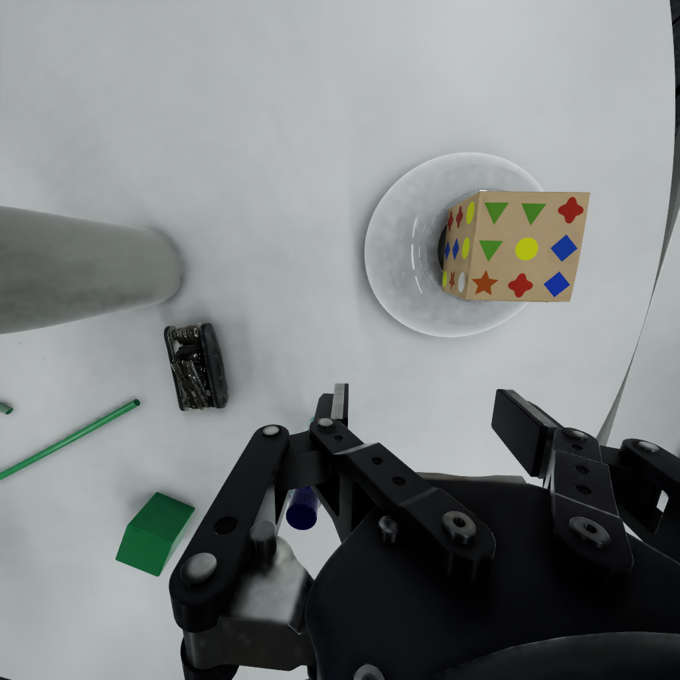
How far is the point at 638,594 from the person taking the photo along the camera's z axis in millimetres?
60

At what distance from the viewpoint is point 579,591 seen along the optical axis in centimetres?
6.1

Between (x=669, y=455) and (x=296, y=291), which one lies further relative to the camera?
(x=296, y=291)

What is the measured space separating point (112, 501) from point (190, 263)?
302 millimetres

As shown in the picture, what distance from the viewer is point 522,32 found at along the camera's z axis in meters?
0.250

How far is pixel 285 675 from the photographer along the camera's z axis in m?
0.430

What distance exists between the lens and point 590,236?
28.2 centimetres

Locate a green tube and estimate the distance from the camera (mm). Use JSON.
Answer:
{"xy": [76, 435], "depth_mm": 349}

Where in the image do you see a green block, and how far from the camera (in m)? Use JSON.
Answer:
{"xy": [149, 541], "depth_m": 0.324}

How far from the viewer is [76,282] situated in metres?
0.187

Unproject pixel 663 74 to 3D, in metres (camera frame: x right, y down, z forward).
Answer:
(0.256, -0.211, 0.251)

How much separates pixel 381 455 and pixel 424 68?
0.310 m

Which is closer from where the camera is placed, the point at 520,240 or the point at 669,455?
the point at 669,455

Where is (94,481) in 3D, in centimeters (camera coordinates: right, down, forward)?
(-28.7, 16.5, 37.1)

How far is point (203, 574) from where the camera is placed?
0.060m

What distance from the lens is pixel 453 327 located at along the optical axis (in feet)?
0.812

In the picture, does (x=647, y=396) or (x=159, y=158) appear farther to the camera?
(x=647, y=396)

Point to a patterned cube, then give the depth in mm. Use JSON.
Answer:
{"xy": [546, 255], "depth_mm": 160}

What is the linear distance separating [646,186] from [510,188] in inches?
6.44

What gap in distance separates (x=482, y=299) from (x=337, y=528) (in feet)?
0.427
